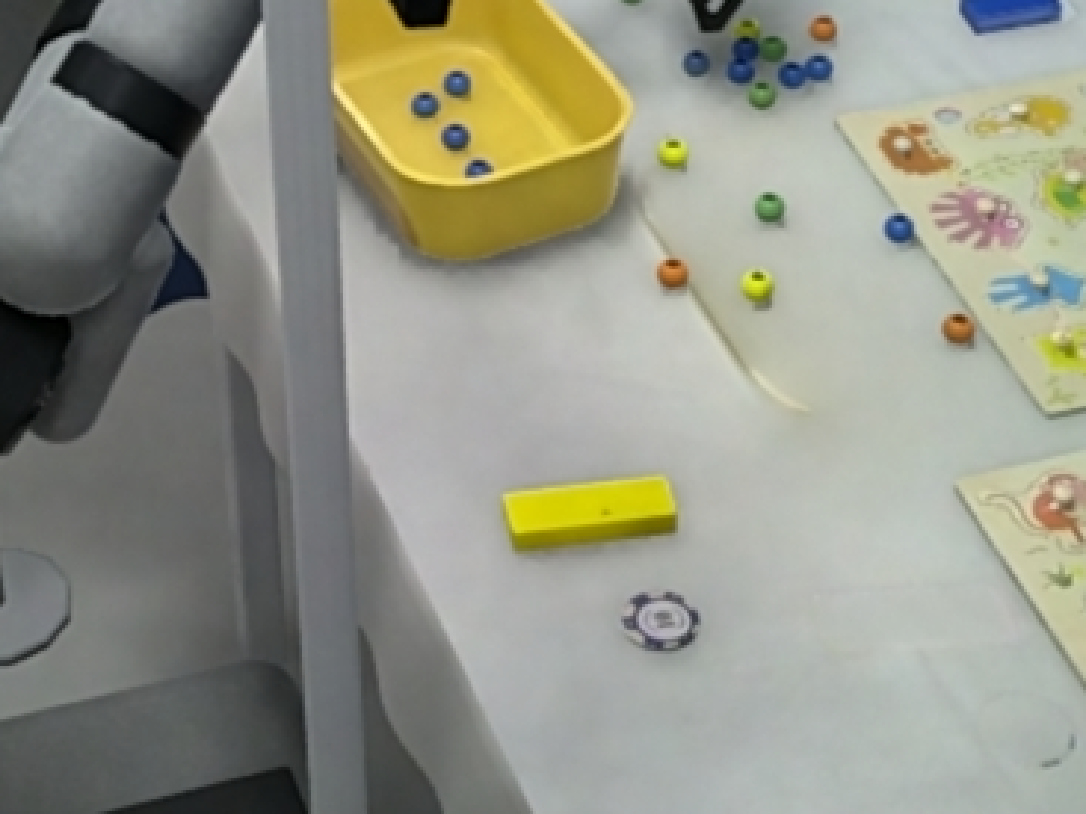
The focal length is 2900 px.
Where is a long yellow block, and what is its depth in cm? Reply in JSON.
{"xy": [605, 513], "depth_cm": 155.6}
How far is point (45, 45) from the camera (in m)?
1.360
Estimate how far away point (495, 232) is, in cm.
175.1
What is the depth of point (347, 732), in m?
1.092
